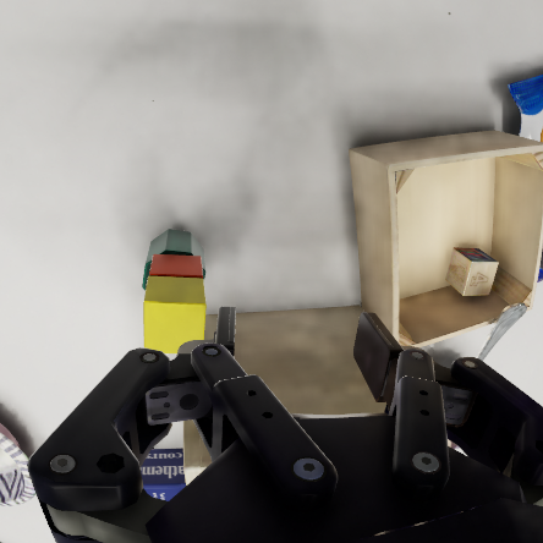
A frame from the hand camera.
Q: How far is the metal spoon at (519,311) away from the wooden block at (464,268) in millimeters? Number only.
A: 59
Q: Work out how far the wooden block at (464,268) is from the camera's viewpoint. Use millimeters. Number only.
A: 291
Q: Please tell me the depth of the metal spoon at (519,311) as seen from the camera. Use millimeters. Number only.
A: 246
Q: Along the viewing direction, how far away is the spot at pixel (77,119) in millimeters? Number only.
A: 221
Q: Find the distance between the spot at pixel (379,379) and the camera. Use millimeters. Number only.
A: 139
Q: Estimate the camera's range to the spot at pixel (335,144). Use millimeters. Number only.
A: 260
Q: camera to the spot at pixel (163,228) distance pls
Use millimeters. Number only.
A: 262
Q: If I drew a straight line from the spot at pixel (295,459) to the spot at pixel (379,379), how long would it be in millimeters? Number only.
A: 76
